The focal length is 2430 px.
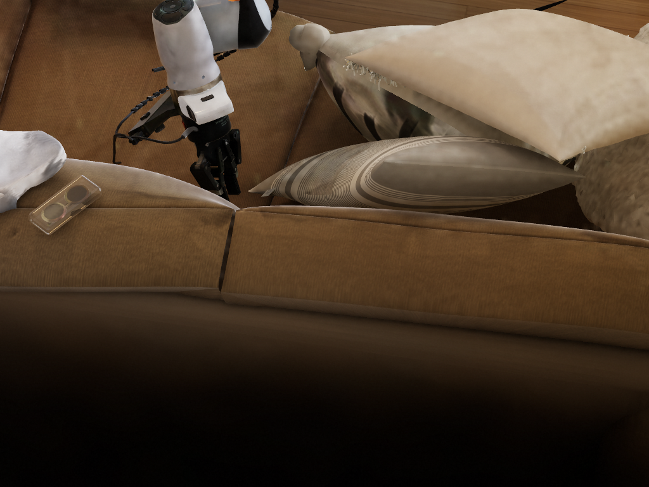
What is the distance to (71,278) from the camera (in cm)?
361.2

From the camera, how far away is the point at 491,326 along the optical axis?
141.56 inches

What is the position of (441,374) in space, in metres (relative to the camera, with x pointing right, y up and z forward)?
(0.177, -0.198, 3.668)

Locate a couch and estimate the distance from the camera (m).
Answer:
(392, 269), 3.565 m

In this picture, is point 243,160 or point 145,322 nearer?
point 145,322

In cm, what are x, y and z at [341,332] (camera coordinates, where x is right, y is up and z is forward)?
(2.6, -13.4, 364.0)

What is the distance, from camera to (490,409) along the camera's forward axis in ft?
12.191

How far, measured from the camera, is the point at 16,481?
161.23 inches

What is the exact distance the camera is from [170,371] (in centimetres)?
378.1

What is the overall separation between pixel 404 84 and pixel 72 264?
0.600m

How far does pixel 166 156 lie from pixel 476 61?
74.1 cm

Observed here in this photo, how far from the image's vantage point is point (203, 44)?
3885 millimetres

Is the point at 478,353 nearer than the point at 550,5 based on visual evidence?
Yes

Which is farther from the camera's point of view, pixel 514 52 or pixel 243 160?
pixel 243 160

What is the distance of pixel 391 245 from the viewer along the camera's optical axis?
3.575 meters

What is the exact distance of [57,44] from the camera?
14.444ft

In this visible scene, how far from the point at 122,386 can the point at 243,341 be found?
25.5cm

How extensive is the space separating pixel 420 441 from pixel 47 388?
601 mm

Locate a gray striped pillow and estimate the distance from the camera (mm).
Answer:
[383, 168], 3595 mm

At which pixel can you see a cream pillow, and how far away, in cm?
(506, 68), 368.9 cm
